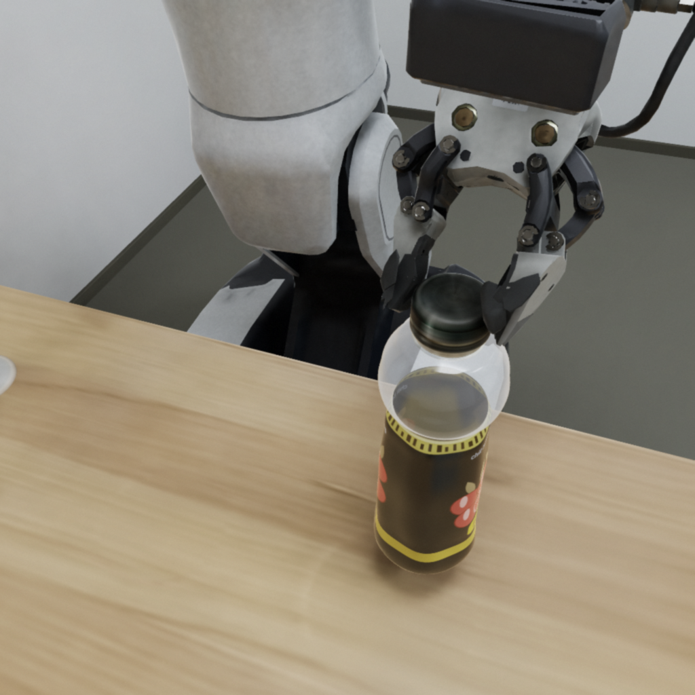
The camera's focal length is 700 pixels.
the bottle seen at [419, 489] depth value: 0.41 m.
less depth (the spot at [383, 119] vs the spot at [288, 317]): The spot at [383, 119].
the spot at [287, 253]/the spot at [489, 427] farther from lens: The spot at [287, 253].
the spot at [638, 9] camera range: 0.32 m.
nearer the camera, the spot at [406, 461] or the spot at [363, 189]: The spot at [406, 461].
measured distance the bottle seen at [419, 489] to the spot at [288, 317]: 1.01 m.
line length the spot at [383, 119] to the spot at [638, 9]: 0.53 m.
